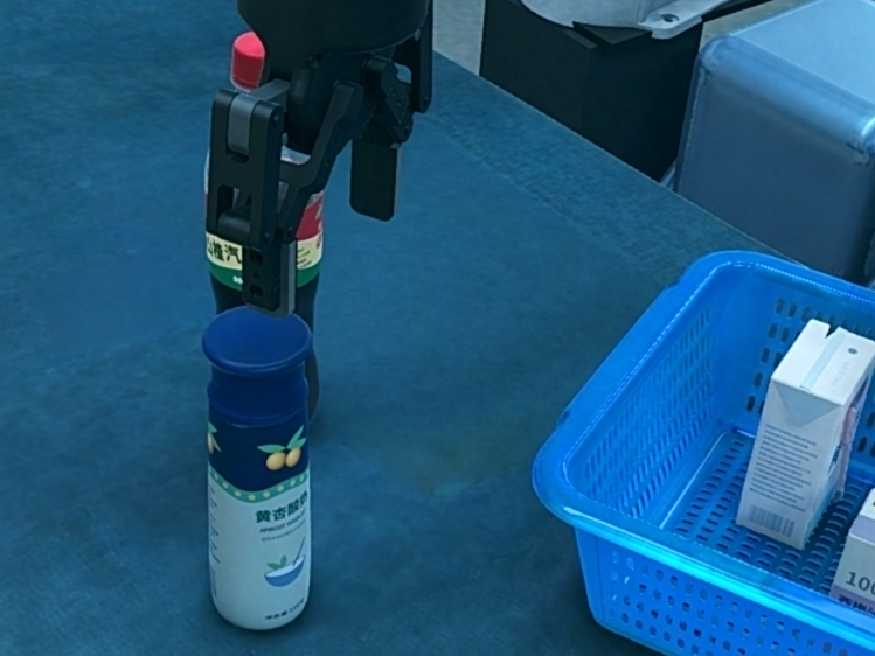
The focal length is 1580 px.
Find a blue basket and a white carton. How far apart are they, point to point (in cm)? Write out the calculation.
Blue basket: pixel (623, 553), depth ≈ 76.3 cm
White carton: pixel (827, 398), depth ≈ 81.1 cm
Gap in the image plane ≈ 13.4 cm
Depth gap = 81.1 − 76.3 = 4.8 cm
Total distance = √(gap in the image plane² + depth gap²) = √(13.4² + 4.8²) = 14.2 cm
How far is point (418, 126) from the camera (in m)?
1.22
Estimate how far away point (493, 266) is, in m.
1.08
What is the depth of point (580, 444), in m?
0.78
